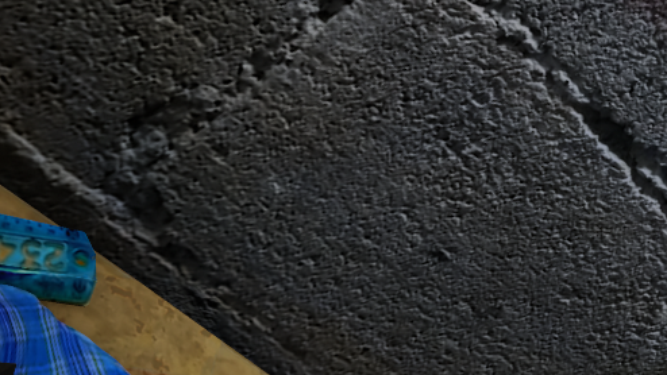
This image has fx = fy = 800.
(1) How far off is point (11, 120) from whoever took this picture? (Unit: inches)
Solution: 14.5 inches
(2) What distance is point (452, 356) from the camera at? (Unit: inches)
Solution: 16.6 inches
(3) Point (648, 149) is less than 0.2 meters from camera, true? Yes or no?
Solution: No
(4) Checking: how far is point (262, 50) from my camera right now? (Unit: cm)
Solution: 32.6 centimeters
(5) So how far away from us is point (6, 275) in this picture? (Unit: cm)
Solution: 35.2 centimeters
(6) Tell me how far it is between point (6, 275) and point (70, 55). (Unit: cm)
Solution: 9.9 centimeters
